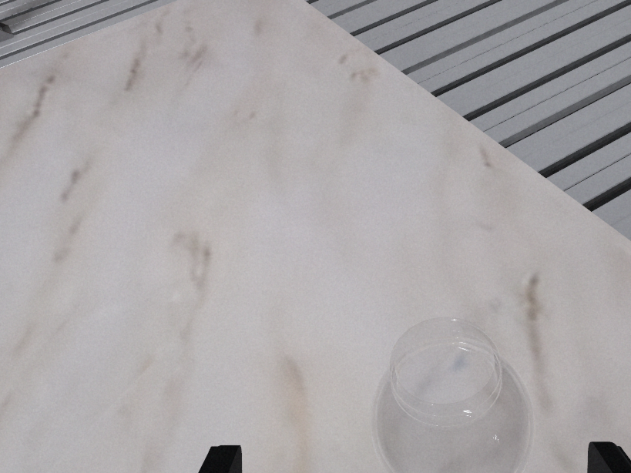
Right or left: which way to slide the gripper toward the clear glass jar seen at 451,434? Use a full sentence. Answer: To grasp the clear glass jar seen at 451,434, the jaws have to slide right.
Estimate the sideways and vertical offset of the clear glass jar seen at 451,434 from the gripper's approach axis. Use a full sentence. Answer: The alignment correction needed for the clear glass jar seen at 451,434 in the gripper's frame is 0.023 m right and 0.043 m down.
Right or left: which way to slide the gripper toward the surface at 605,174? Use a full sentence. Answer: To grasp the surface at 605,174, the jaws have to slide right.
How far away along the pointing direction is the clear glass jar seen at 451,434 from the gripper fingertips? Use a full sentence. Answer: Moving straight along its axis, the tool tip reaches the level of the clear glass jar seen at 451,434 after 0.115 m.
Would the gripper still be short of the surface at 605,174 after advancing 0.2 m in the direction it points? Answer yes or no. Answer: yes
